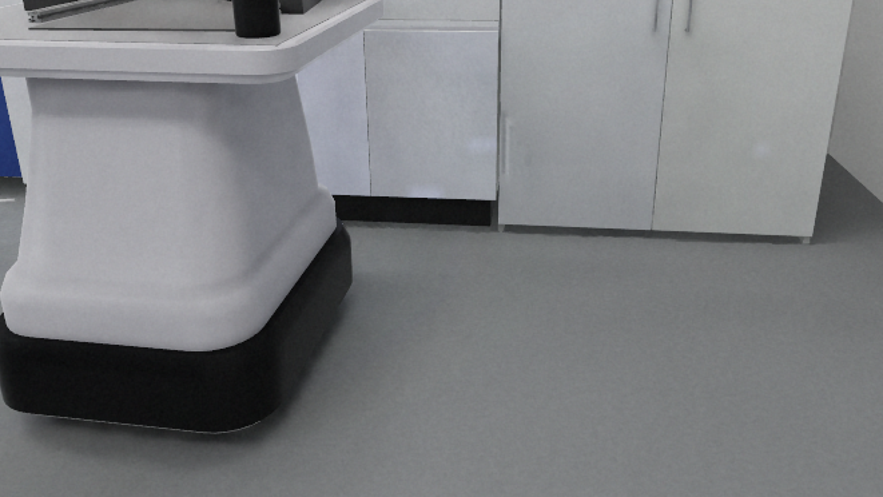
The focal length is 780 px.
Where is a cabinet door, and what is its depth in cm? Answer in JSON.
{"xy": [436, 79], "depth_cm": 218.2}
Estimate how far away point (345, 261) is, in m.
1.845
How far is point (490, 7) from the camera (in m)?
2.106
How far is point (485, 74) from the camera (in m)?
2.160
